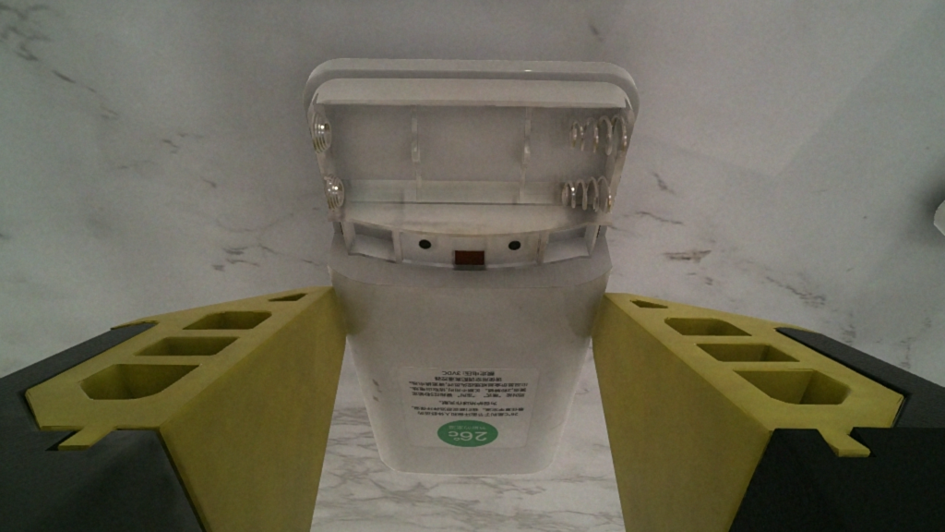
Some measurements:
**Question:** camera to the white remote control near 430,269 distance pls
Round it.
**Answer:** 10 centimetres

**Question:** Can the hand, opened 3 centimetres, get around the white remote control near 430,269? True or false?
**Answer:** false

